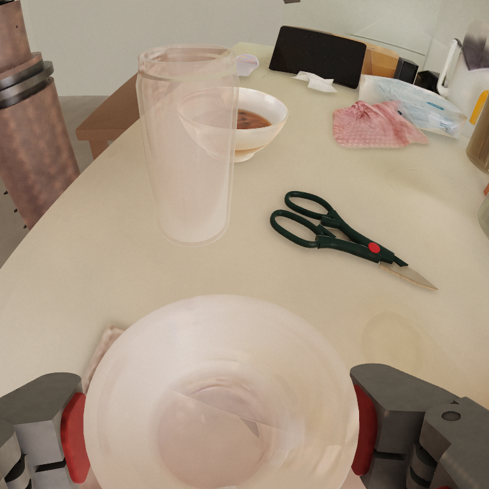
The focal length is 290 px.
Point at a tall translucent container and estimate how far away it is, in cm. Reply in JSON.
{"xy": [206, 86], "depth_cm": 17.2}
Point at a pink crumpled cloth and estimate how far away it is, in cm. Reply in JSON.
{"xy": [389, 128], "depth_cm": 47.2}
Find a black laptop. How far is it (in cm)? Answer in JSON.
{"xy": [300, 53], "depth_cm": 66.9}
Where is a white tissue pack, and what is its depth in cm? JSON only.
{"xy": [429, 116], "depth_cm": 49.1}
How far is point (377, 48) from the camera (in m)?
0.682
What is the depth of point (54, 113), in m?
0.411
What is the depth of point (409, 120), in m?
0.520
